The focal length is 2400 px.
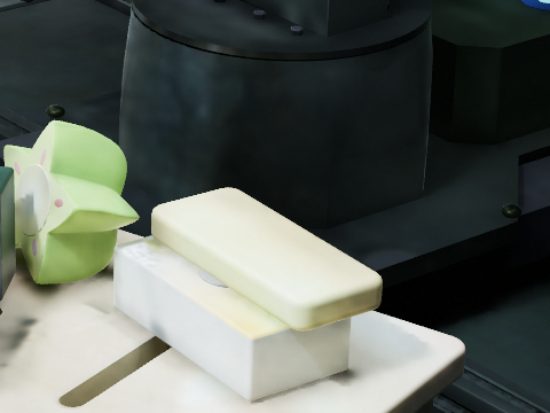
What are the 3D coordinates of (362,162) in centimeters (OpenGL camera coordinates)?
(3.5, 1.8, -95.4)

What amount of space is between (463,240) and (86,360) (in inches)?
11.09

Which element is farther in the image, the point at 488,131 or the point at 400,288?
the point at 488,131

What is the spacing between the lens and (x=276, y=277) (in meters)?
0.685

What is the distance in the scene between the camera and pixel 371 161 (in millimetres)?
957

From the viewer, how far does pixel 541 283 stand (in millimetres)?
1013

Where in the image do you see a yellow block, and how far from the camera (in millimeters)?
(283, 274), 686 millimeters

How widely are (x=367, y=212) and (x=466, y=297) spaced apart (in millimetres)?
64

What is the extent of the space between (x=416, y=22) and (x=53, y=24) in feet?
1.173

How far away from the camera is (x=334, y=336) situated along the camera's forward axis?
69.2 cm

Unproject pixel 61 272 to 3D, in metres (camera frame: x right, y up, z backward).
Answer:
(-0.066, -0.020, -0.741)

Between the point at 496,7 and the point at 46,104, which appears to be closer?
the point at 496,7

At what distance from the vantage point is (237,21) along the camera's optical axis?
954 millimetres

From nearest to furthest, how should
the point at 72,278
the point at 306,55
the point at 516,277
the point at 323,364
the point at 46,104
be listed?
the point at 323,364 < the point at 72,278 < the point at 306,55 < the point at 516,277 < the point at 46,104

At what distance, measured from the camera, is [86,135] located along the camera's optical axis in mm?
742

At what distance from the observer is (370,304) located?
0.687m

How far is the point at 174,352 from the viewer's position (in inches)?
27.88

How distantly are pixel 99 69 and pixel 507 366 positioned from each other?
1.153 ft
